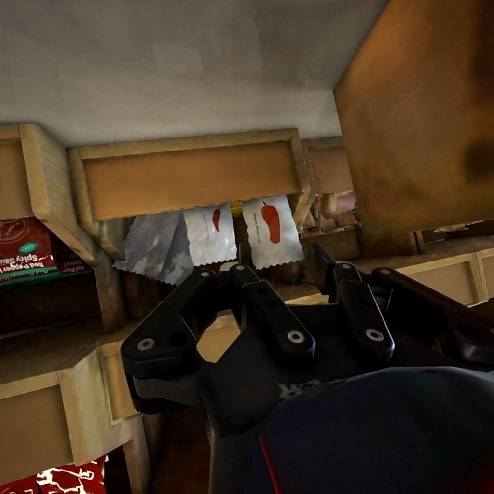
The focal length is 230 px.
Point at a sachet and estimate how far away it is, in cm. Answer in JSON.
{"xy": [204, 234], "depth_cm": 18.4}
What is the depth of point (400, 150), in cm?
10.3
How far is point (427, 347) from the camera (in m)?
0.080
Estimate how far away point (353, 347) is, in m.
0.076
